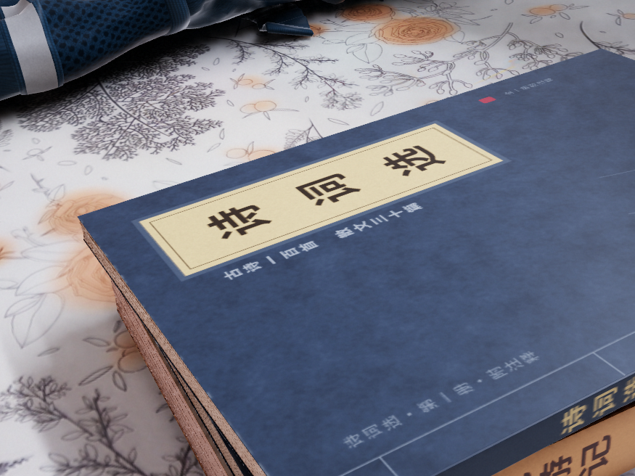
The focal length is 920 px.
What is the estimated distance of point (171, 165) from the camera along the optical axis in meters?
0.344

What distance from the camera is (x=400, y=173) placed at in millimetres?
248

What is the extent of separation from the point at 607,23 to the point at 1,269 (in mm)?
297

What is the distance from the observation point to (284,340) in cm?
18.9

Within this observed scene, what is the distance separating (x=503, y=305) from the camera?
19.3cm

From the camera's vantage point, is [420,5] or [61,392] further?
[420,5]

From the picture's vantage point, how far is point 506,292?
0.645 feet

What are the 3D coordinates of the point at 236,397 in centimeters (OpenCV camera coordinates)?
(-1.5, 3.0, 17.5)

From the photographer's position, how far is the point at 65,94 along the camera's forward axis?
0.416m

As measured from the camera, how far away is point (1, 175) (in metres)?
0.350

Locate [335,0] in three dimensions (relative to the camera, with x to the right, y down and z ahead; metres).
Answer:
(0.009, -0.122, 0.474)

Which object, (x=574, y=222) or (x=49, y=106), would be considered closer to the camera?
(x=574, y=222)

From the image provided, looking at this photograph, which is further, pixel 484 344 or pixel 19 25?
pixel 19 25

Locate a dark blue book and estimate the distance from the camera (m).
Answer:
[415, 309], 0.194 m

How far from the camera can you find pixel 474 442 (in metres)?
0.159

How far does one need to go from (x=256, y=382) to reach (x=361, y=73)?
0.823ft

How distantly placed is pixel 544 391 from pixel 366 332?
39 mm

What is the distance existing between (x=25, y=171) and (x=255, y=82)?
0.110 m
